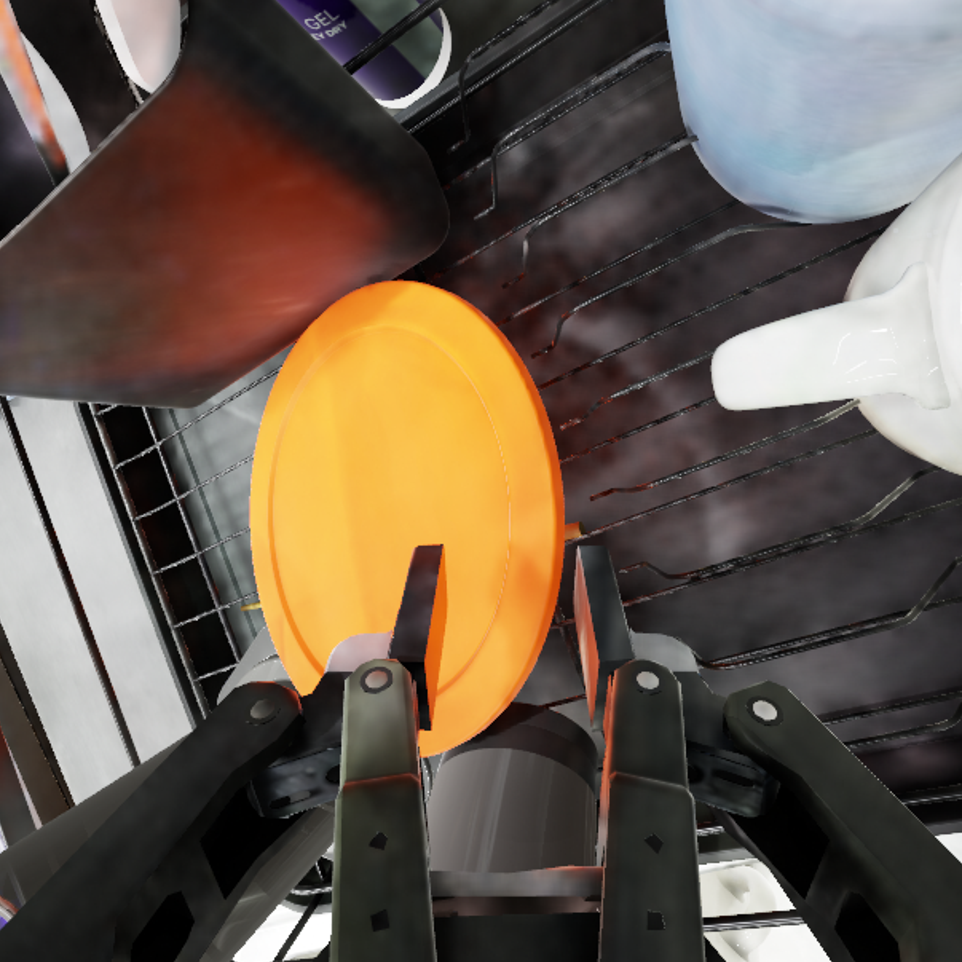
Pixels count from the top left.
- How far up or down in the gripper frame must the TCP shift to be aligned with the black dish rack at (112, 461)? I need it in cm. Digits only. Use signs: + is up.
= -4.5
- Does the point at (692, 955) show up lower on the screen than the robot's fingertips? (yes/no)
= yes
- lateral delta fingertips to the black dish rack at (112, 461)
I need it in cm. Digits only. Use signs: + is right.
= -19.1
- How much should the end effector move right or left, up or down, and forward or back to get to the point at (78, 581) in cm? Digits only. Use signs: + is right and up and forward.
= [-27.0, -15.5, 17.4]
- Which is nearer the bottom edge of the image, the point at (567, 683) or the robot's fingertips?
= the point at (567, 683)
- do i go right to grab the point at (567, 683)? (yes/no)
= yes
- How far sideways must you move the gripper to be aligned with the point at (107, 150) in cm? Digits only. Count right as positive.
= -8.4
